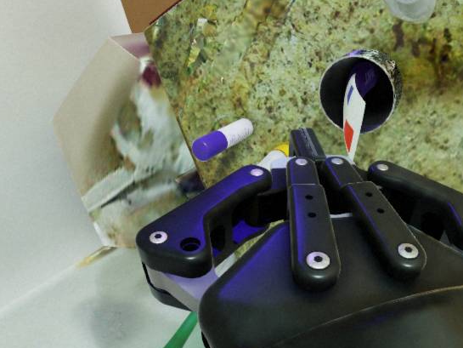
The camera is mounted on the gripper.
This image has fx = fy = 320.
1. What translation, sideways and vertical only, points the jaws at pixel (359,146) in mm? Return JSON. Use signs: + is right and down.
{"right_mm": 129, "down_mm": 110}
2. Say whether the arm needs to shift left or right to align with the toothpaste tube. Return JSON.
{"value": "right"}
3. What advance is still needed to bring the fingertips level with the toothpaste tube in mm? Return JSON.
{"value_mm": 112}
